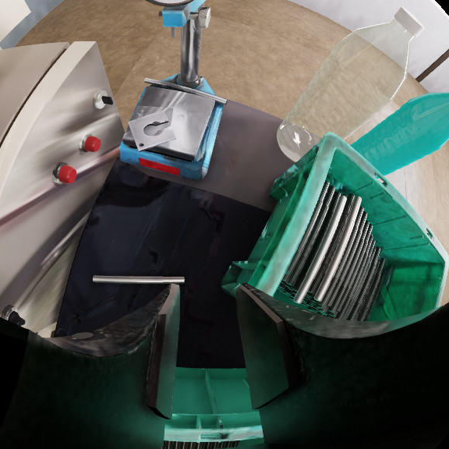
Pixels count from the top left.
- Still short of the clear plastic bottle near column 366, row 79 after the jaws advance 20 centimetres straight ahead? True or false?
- False.
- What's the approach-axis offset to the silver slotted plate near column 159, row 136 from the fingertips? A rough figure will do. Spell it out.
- Twenty-three centimetres.
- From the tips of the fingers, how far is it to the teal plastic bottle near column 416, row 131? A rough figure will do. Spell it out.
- Thirty-two centimetres.
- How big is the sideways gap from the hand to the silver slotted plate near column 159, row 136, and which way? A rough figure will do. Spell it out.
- Five centimetres to the left.
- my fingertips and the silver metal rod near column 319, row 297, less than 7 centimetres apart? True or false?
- False.
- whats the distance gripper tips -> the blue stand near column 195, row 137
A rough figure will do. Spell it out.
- Twenty-three centimetres.
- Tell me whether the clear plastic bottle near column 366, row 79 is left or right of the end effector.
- Right.
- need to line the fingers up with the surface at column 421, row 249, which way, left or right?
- Right.
